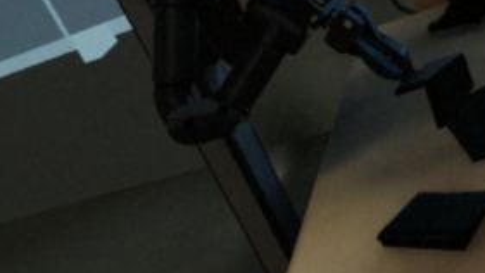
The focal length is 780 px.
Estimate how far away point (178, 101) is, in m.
1.462
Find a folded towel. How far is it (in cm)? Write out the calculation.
Position in the image: (440, 83)
Endpoints: (420, 67), (465, 103)
Apparent size = √((465 − 420)² + (103 − 67)²) = 58 px
True size ≈ 10.8 cm
Distance = focal length × true size ÷ apparent size = 780 × 10.8 ÷ 58 = 145.2 cm
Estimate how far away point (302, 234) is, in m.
1.599
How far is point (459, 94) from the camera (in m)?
1.430
